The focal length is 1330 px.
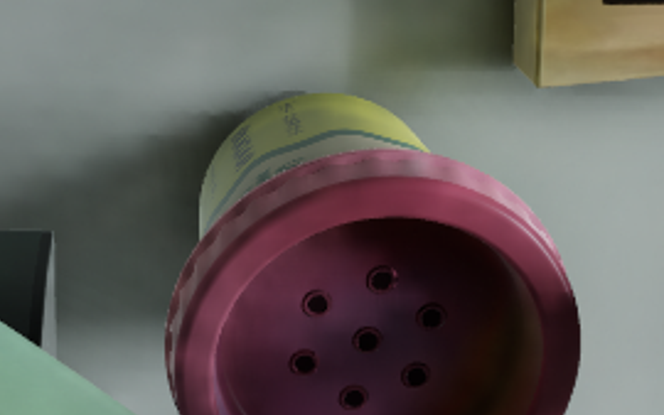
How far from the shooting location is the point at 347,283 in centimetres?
16.6

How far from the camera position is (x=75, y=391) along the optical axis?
0.099m

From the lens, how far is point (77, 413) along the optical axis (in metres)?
0.097

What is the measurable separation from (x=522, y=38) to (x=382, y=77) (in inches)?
0.84

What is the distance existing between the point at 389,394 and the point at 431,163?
33mm

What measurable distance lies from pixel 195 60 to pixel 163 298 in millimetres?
40

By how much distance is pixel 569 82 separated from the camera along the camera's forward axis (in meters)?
0.197

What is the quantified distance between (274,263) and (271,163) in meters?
0.020

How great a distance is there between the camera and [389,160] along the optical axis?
0.519 ft

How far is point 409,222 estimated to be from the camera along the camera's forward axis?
164 mm

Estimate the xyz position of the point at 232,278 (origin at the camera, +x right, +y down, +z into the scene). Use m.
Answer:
(-0.012, 0.008, 0.154)

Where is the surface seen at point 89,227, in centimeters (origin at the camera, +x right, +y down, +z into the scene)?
(-3.8, 0.3, 20.8)

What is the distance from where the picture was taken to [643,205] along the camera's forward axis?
22.1 centimetres

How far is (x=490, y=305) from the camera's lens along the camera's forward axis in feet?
0.559

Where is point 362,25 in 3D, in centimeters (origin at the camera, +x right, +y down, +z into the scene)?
(0.4, -2.7, 20.3)

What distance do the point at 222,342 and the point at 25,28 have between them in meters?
0.061

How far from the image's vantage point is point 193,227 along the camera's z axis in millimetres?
211

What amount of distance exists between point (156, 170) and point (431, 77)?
4.4 centimetres
